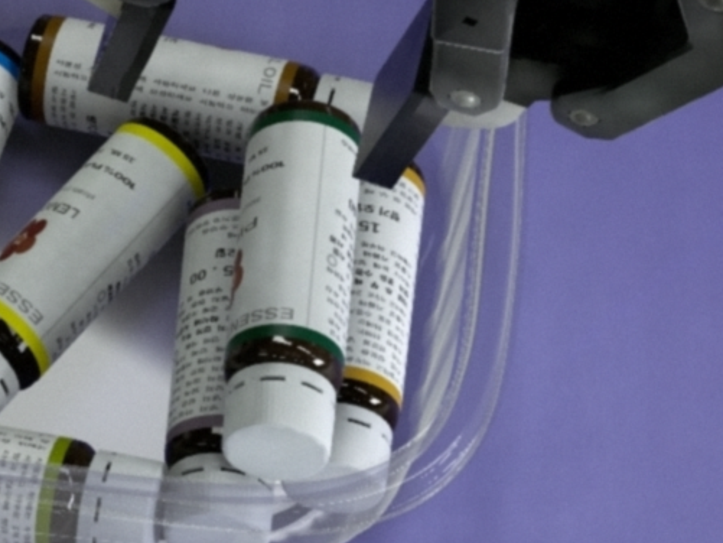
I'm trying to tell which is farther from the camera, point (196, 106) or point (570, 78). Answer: point (196, 106)
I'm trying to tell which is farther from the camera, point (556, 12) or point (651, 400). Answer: point (651, 400)
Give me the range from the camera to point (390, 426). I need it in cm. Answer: 60.0 centimeters
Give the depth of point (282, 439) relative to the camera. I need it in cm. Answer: 56.9 centimeters
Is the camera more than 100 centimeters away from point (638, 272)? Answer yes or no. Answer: no
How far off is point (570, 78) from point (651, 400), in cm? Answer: 16.5 centimeters
